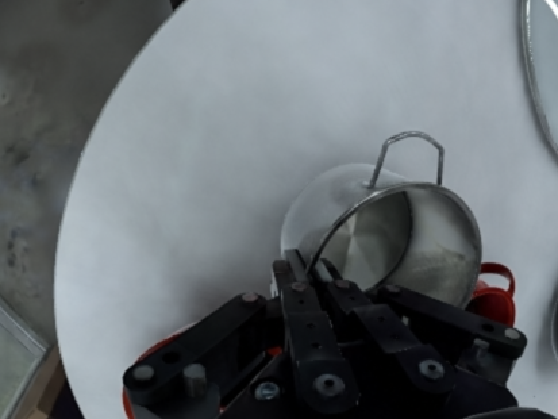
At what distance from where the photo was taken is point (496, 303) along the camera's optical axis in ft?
0.766

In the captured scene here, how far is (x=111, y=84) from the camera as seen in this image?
0.858 meters

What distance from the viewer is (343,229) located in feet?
0.688

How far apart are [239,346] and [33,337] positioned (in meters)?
1.323

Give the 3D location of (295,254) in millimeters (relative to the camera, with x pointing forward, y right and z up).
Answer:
(158, 7, -20)

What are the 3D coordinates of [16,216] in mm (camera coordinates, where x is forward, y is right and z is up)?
(905, -832, -16)

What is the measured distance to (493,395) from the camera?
0.238ft

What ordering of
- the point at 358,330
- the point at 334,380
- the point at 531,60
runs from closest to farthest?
the point at 334,380
the point at 358,330
the point at 531,60

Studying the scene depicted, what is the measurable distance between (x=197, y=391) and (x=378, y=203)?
0.162m

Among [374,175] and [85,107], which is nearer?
[374,175]

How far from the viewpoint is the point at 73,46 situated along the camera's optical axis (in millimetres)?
802

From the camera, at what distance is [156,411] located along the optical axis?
0.236 ft

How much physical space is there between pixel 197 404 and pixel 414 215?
18.1 centimetres

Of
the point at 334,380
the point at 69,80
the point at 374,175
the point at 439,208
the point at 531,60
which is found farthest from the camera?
the point at 69,80

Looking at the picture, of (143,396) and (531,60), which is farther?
(531,60)

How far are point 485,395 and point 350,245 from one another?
14.3 cm

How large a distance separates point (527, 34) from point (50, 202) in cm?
115.0

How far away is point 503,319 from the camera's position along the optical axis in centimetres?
22.8

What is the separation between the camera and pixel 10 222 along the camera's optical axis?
35.63 inches

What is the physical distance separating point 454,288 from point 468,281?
1.1 centimetres

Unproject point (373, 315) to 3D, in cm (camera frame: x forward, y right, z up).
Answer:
(10.0, 2.9, -3.1)

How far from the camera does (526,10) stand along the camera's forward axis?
8.76 inches
